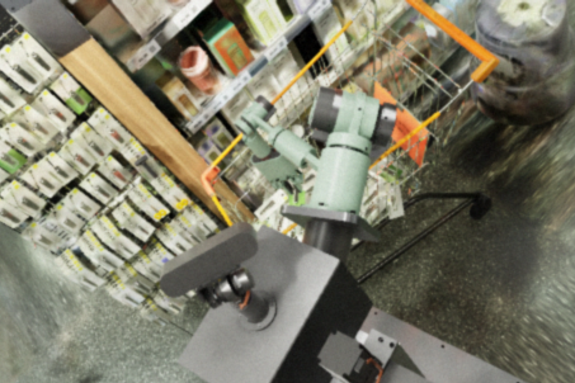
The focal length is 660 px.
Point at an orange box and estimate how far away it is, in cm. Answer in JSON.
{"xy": [225, 47], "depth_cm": 199.1}
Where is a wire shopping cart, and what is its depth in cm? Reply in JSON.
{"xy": [406, 122], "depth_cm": 201.5}
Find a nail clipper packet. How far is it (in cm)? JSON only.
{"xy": [206, 221], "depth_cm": 214.9}
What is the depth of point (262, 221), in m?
2.200
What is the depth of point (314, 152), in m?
1.676
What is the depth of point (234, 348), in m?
1.066
